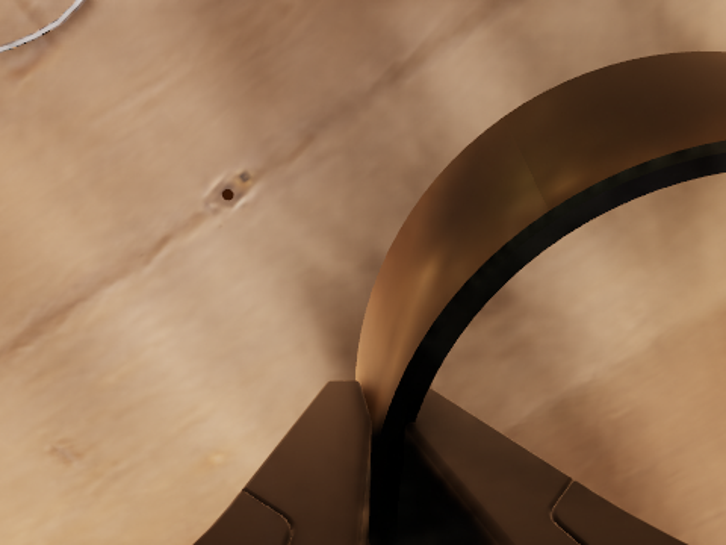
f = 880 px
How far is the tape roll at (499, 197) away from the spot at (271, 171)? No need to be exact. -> about 0.08 m
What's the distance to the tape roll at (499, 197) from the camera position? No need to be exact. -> about 0.09 m
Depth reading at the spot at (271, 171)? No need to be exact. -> about 0.16 m
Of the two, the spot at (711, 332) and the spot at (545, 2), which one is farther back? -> the spot at (711, 332)
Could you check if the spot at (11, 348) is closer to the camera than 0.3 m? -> yes
